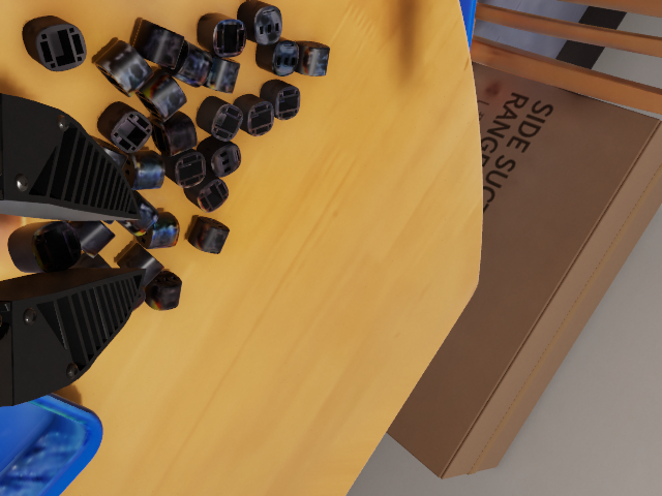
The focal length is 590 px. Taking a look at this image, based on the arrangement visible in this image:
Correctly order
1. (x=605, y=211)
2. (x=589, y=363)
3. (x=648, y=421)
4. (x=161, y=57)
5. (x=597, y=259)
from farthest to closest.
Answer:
(x=589, y=363) → (x=648, y=421) → (x=597, y=259) → (x=605, y=211) → (x=161, y=57)

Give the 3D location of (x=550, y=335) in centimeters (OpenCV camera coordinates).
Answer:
(55.8, 22.2, 149.0)

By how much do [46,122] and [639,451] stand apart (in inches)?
71.43

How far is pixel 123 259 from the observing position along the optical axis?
25.4 cm

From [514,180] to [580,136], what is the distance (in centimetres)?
18.2

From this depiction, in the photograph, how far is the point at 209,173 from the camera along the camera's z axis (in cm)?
26.6

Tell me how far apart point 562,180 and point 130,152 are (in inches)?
53.32

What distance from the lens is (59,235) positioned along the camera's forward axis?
0.18 metres

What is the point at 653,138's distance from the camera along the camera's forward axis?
1.33 m

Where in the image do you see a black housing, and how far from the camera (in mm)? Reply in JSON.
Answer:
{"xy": [52, 249], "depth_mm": 183}

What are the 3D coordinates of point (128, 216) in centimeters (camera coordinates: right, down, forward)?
(-6.0, -0.9, 17.4)

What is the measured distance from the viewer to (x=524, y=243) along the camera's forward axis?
4.688 ft

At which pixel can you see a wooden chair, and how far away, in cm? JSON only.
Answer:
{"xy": [596, 84], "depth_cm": 84.2}

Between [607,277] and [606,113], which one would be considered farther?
[607,277]

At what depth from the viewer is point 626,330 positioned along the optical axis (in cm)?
169.7

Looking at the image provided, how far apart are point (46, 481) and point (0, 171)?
0.19m

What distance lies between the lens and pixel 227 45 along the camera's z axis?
0.24 meters

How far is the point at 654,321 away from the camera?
1.67 meters

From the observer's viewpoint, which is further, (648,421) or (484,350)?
(648,421)
